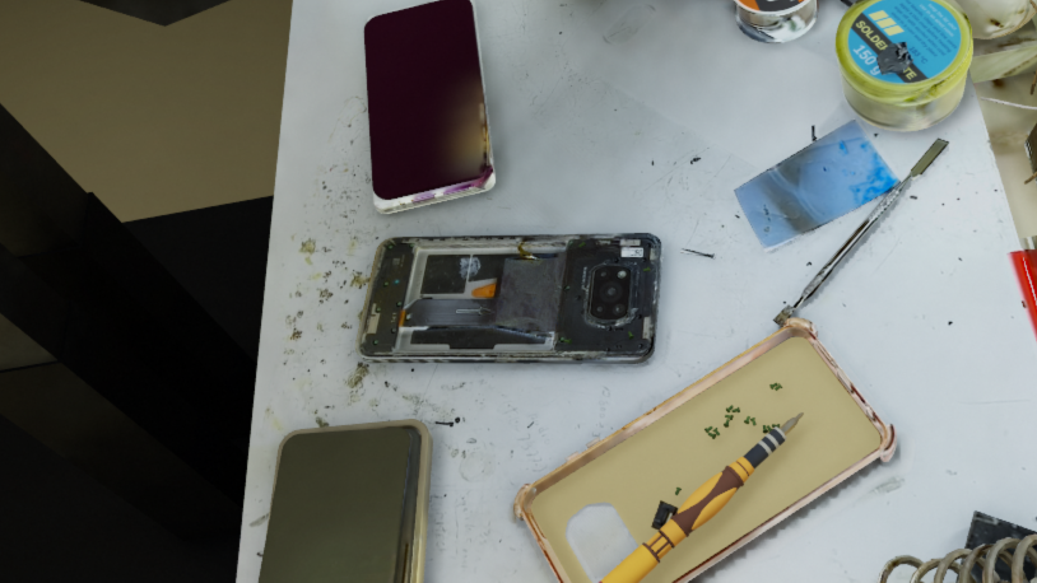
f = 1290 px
How much distance lies between the disassembled phone located at (417, 307) and the maroon phone located at (410, 158), point to point?
A. 98 millimetres
B. 59 millimetres
C. 21 millimetres
D. 35 millimetres
Answer: A
Ignore everything else; how wide is the maroon phone located at (410, 158)?
A. 162 millimetres
B. 74 millimetres
Answer: B
Give the depth of the disassembled phone located at (417, 307) relative to the camera.
A. 410 millimetres
B. 712 millimetres
Answer: B
depth from camera for the maroon phone located at (410, 158)
A. 269 millimetres
B. 453 millimetres
C. 160 millimetres
D. 763 millimetres
Answer: D
